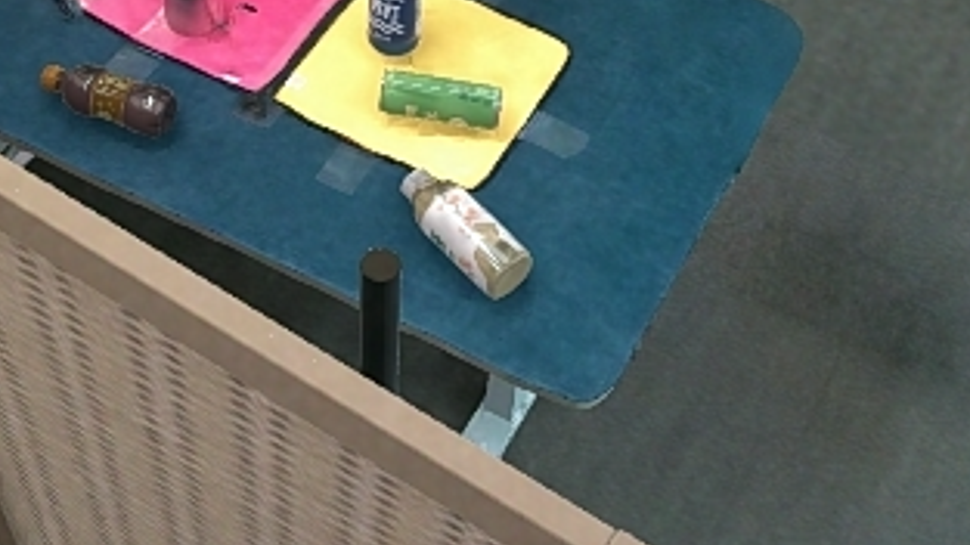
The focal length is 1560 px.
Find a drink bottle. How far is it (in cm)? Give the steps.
Location: (509, 264)
Endpoints: (418, 186), (517, 284)
Size in pixels = sqrt((517 - 418)^2 + (284 - 186)^2) = 139 px
Physical size ≈ 16.6 cm
Depth = focal length * physical size / size in pixels = 1560 * 16.6 / 139 = 186.3 cm
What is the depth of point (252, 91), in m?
1.940
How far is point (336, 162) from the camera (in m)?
1.903
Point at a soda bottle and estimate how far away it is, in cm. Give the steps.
Location: (156, 109)
Endpoints: (56, 79), (173, 118)
Size in pixels = sqrt((173 - 56)^2 + (118 - 79)^2) = 123 px
Physical size ≈ 14.0 cm
Depth = focal length * physical size / size in pixels = 1560 * 14.0 / 123 = 177.6 cm
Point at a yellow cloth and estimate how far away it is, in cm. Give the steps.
Location: (528, 57)
Endpoints: (279, 89), (557, 82)
Size in pixels = sqrt((557 - 279)^2 + (89 - 82)^2) = 278 px
Physical size ≈ 35.3 cm
Depth = focal length * physical size / size in pixels = 1560 * 35.3 / 278 = 198.1 cm
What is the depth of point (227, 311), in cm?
63.8
